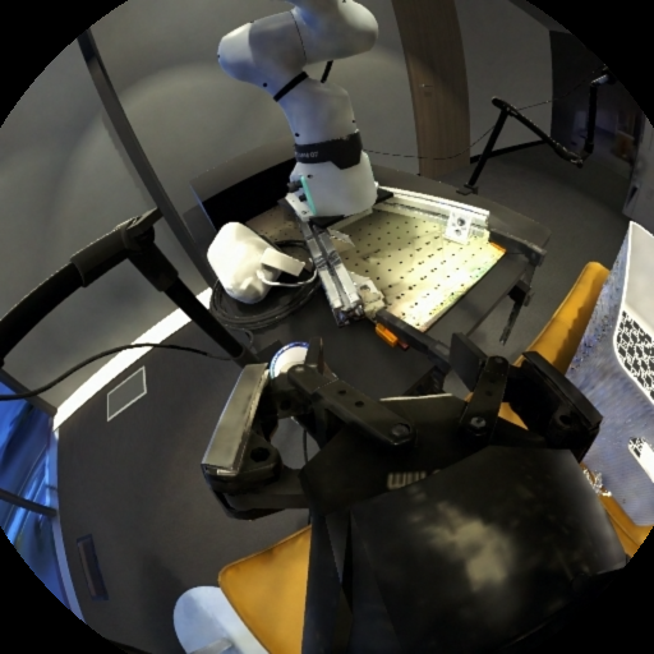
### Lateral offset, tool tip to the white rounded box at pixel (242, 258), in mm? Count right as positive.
-164

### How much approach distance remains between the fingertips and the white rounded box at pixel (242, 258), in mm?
195

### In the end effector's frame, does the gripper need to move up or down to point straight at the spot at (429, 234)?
up

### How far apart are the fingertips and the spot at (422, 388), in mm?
199

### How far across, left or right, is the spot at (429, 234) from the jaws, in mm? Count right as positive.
+135

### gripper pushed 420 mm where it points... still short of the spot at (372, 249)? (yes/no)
No.

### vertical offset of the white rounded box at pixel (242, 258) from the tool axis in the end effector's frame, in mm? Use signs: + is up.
+31

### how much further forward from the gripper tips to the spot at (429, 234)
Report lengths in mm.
314

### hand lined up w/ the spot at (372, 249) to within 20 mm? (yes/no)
No.

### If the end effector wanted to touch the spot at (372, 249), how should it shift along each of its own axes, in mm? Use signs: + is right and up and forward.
+28, +33, +301

